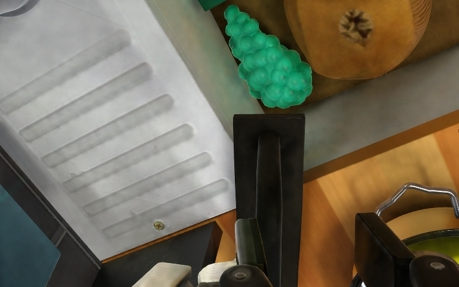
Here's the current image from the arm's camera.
Input: Can you tell me how I should move the hand, sideways, vertically and forward or back, to get to the surface at <369, 119> (cm)? Use a full sentence.
Output: My fingers reach the surface at <369, 119> once I move 5.5 centimeters to the right, 2.3 centimeters up and 10.4 centimeters forward.
Input: from the fingertips, is the surface at <297, 54> under 30 centimeters away
Write 1 for yes and 0 for no.
Output: 1
Input: Approach-axis distance from fingertips to the small steel pan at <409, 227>, please. Use cm. Use a full sentence.
Output: In the gripper's forward direction, the gap from the tips to the small steel pan measures 5.8 centimeters.
Input: Is the small steel pan sitting left or right of the fingertips? Use a full sentence.
Output: The side of the gripper that the small steel pan is on is the right.
Input: Looking at this photo, what's the depth of the green toy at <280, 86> (cm)? Use a full sentence.
Output: Looking through the camera, the green toy is about 29.0 centimeters away.
Input: Is the surface at <290, 92> less than 10 centimeters away from the gripper tips or not? Write 1 for yes and 0 for no.
Output: 0
